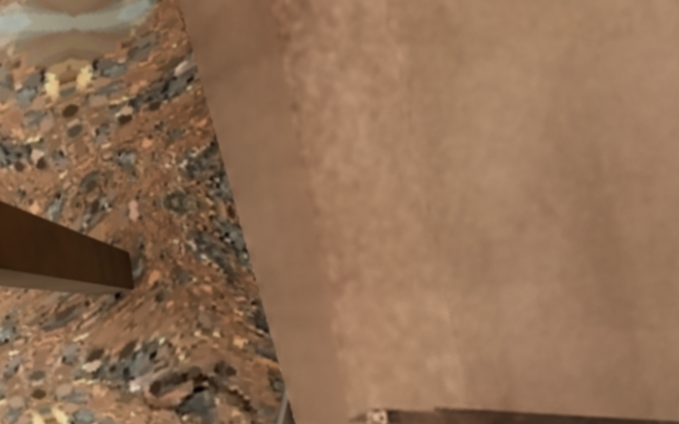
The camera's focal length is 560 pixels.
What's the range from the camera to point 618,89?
44.7 cm
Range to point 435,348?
41.4 cm
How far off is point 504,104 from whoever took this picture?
44.2 cm
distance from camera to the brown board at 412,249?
42.4 cm
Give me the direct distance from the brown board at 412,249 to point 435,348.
7.7 cm
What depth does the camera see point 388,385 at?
40.9 cm
